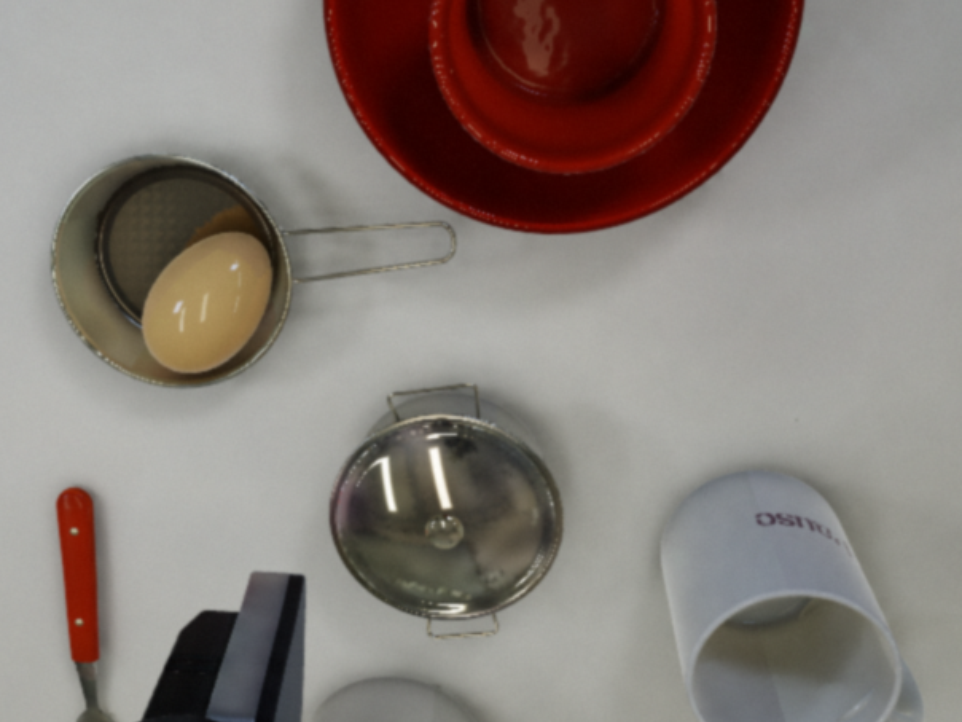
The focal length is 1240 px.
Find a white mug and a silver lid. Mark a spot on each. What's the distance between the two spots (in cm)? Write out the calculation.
White mug: at (765, 536), depth ≈ 49.0 cm
Silver lid: at (427, 494), depth ≈ 50.9 cm
Difference across the image ≈ 13.3 cm
Depth difference = 50.9 - 49.0 = 1.9 cm
Total distance = sqrt(difference across the image^2 + depth difference^2) = sqrt(13.3^2 + 1.9^2) = 13.4 cm
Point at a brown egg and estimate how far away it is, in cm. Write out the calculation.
Position in the image: (217, 284)
Edges: (164, 366), (251, 236)
Span in the image = sqrt((251 - 164)^2 + (366 - 236)^2) = 156 px
Physical span ≈ 6.4 cm
Distance from the camera = focal length * physical span / span in the image = 1240 * 6.4 / 156 = 50.9 cm
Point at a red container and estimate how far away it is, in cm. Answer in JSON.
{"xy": [520, 53], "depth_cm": 48.0}
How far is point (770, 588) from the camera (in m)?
0.457
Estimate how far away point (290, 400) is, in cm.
55.2
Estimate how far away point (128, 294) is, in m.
0.539
